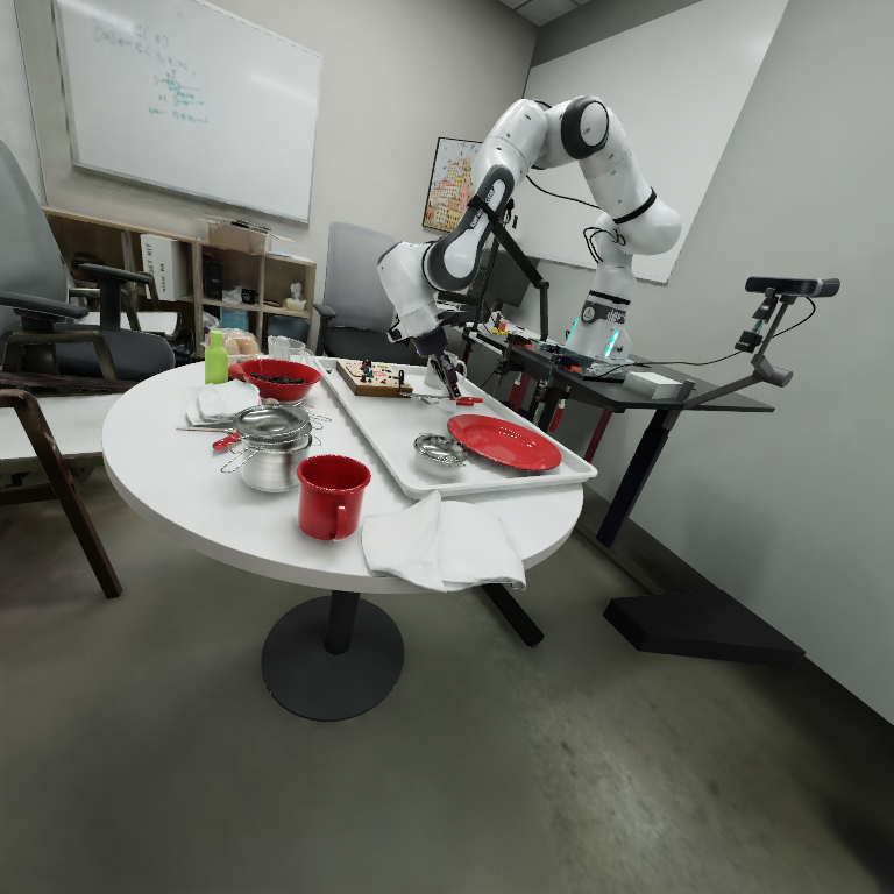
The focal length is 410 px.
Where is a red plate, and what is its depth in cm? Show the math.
Location: (519, 451)
Edges: (447, 423), (560, 461)
Size in pixels = sqrt((560 - 447)**2 + (461 - 423)**2) = 119 px
True size ~ 25.4 cm
Depth = focal length * true size / size in pixels = 410 * 25.4 / 119 = 87.5 cm
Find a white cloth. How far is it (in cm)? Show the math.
Location: (469, 552)
Edges: (362, 543), (507, 539)
Size in pixels = sqrt((507 - 362)**2 + (543 - 539)**2) = 145 px
True size ~ 20.8 cm
Depth = focal length * true size / size in pixels = 410 * 20.8 / 145 = 58.8 cm
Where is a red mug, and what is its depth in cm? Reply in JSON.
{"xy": [324, 501], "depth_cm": 48.8}
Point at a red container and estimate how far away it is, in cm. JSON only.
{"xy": [269, 390], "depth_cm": 81.2}
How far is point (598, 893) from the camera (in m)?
0.84
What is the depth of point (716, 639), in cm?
146.9
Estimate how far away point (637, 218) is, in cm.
98.4
